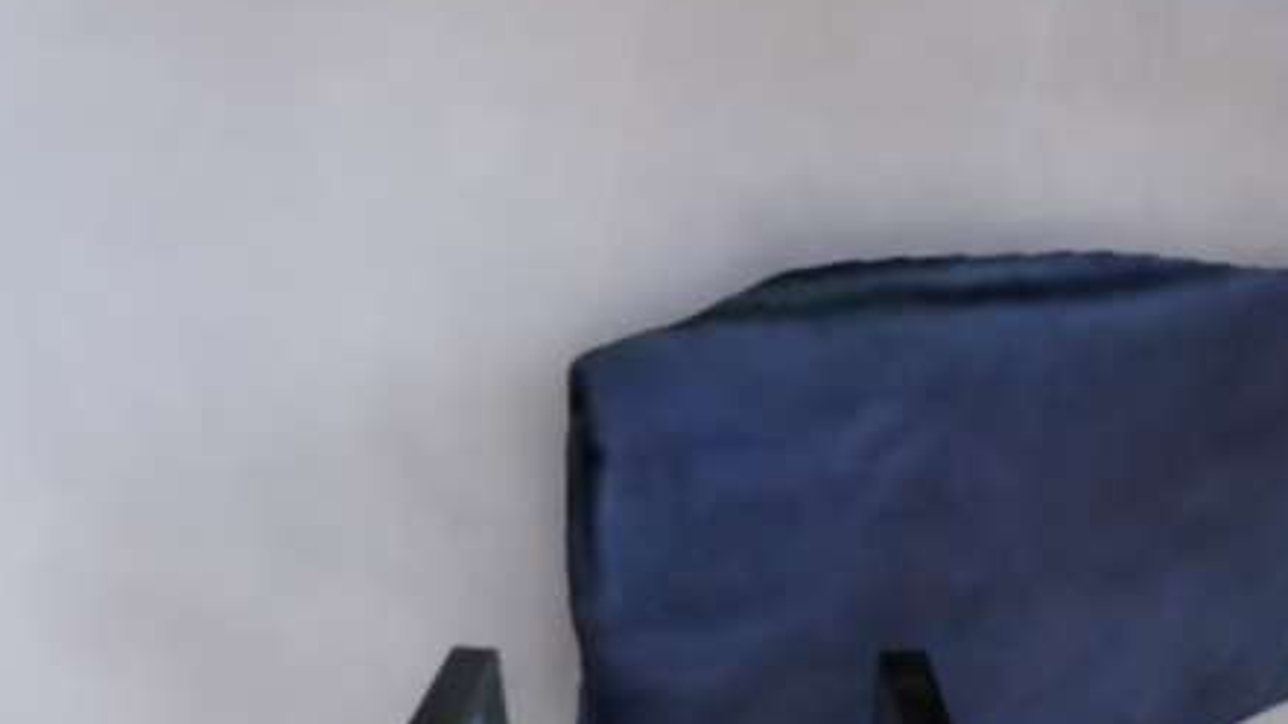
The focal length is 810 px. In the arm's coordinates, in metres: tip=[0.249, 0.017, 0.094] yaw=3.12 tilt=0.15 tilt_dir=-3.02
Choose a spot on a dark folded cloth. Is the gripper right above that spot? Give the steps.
Dark folded cloth: pixel (1146, 471)
Where the gripper would land: (680, 659)
Offset right in the picture ~ 0.094 m
Offset up in the picture ~ 0.026 m
Picture right, in the arm's axes = (cos(yaw), sin(yaw)) = (cos(3.12), sin(3.12)) = (-1.000, 0.022)
Picture up, in the arm's axes = (-sin(yaw), cos(yaw)) = (-0.022, -1.000)
Move = offset right * picture right + offset up * picture up = 0.094 * (-1.000, 0.022) + 0.026 * (-0.022, -1.000) = (-0.095, -0.024) m
Target = tip + move = (0.249, 0.017) + (-0.095, -0.024) = (0.154, -0.007) m
Length of the move = sqrt((-0.095)**2 + (-0.024)**2) = 0.098 m
Lined up (within 0.02 m)? 0.098 >= 0.02, so no
